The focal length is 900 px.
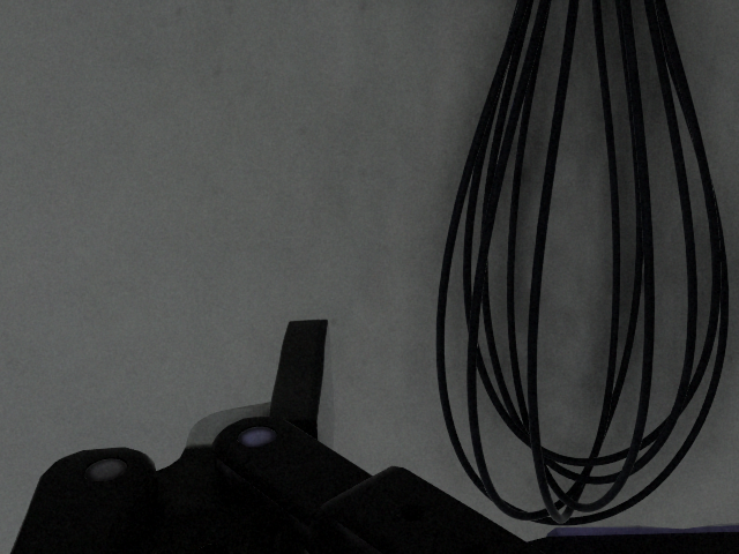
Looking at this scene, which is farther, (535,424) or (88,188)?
(88,188)

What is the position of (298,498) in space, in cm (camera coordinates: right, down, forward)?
(-0.8, 2.6, 10.4)

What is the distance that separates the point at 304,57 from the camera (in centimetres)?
20.2

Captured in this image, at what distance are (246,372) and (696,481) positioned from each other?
122 mm

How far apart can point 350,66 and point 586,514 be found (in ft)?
0.44

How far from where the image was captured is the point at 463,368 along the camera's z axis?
22.8 cm

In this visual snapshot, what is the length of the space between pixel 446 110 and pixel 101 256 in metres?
0.09

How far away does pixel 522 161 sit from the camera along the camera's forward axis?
0.673ft

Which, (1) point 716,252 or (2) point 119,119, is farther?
(2) point 119,119

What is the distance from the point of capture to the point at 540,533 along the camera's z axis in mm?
245

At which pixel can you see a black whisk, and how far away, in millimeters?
(519,27), 171 millimeters

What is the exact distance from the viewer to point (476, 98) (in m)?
0.20

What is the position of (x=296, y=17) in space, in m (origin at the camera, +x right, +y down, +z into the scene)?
(-0.016, -0.057, 0.199)

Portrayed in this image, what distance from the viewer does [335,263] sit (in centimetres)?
21.9

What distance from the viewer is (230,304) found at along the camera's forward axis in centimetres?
22.4

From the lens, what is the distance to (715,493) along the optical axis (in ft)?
0.79

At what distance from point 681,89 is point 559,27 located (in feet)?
0.12
